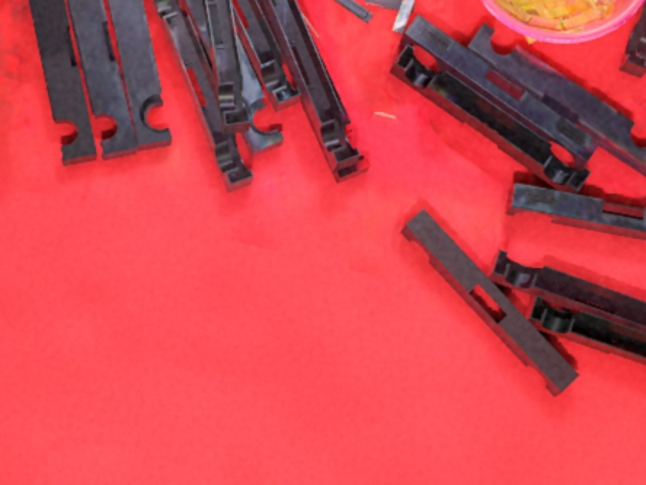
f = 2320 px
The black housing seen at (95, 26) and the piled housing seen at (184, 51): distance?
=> 8 centimetres.
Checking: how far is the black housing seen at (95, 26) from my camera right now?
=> 197 centimetres.
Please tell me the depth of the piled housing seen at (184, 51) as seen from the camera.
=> 199 centimetres.
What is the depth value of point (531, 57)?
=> 201 centimetres.
